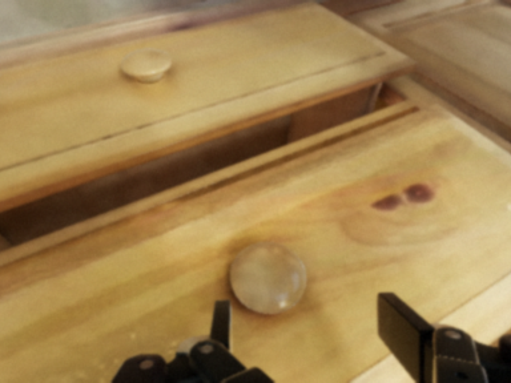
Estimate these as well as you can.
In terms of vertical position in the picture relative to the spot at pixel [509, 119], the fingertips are further down.
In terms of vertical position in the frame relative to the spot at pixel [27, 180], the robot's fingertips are further down.
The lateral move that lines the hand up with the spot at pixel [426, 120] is 15.7 cm right.
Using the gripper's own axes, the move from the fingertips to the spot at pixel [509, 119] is 25.6 cm right, 11.3 cm up and 19.6 cm forward.
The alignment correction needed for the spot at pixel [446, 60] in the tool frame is 25.0 cm right and 20.1 cm up.
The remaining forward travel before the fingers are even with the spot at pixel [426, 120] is 17.6 cm.
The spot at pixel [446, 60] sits 45.0 cm from the camera.
